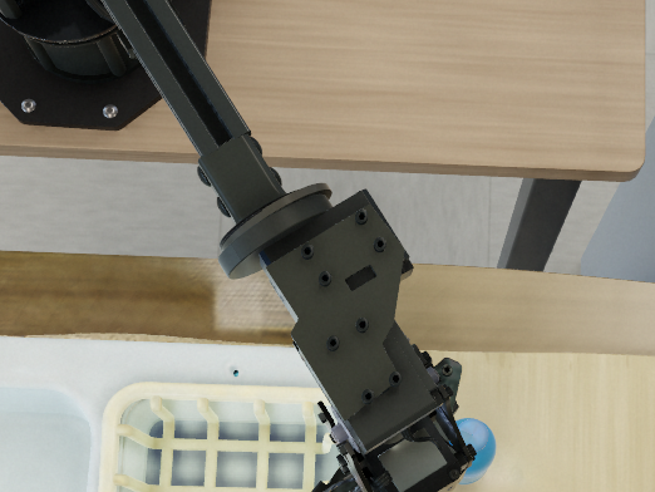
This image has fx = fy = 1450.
Measure how far the spot at pixel [626, 309] and the spot at pixel [78, 98] are from each other. Answer in meters. Reply in plain English.
=> The distance is about 0.363 meters.
what depth is the spot at pixel [602, 168] at
Answer in meters. Reply in plain English.
=> 0.905 meters from the camera.
If I drew a straight line from the spot at pixel [93, 128] to the spot at pixel [15, 350], how long would it be, in meters? Reply in plain English.
=> About 0.191 meters, straight-line.
